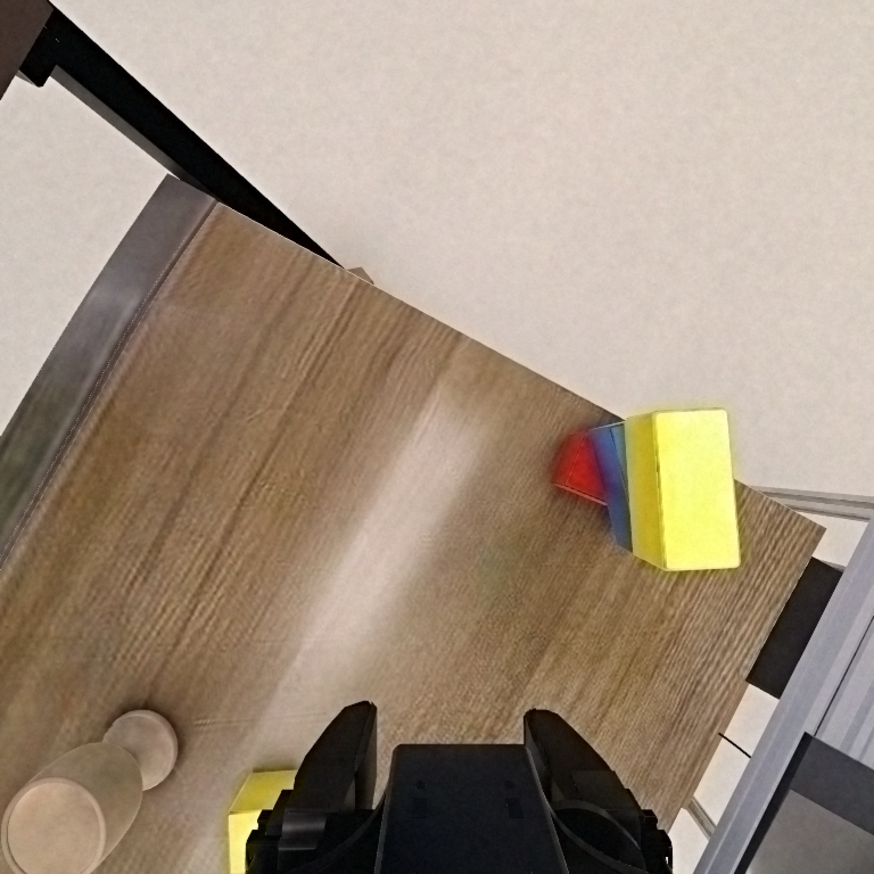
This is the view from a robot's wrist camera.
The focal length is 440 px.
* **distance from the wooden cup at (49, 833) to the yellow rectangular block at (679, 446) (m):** 0.33
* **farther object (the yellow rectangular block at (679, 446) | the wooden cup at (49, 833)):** wooden cup
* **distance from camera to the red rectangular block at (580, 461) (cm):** 23
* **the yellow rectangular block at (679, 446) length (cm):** 6
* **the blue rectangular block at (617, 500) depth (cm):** 21
